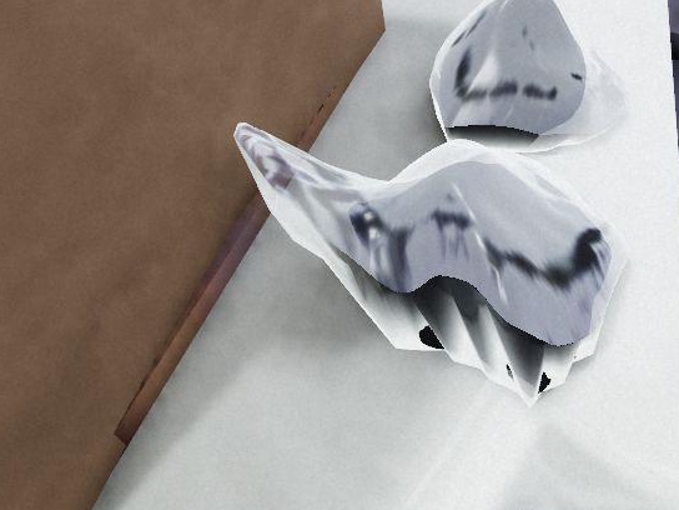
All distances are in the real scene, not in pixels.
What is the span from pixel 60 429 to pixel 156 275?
5.5 cm

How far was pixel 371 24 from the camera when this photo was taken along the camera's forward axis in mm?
333

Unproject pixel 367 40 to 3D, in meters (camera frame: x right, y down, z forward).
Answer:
(0.023, -0.121, 0.332)

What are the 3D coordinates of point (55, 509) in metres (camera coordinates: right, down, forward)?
(-0.072, 0.071, 0.170)

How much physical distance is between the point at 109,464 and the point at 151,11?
13.7 centimetres

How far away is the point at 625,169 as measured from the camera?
0.238 metres

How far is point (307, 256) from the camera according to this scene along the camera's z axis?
9.39 inches

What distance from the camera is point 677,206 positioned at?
8.53 inches

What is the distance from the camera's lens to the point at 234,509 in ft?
0.568

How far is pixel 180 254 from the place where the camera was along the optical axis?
0.705 ft

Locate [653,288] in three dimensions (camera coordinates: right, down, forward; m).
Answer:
(0.125, 0.013, 0.191)

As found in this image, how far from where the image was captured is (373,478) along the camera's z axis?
169mm

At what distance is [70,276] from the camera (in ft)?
0.563

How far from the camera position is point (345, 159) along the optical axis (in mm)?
278
